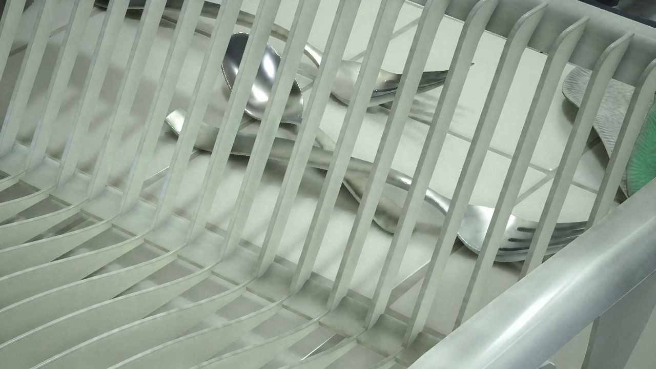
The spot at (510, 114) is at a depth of 29.3 inches.
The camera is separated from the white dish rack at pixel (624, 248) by 18.2 inches.
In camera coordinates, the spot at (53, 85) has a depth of 25.9 inches.
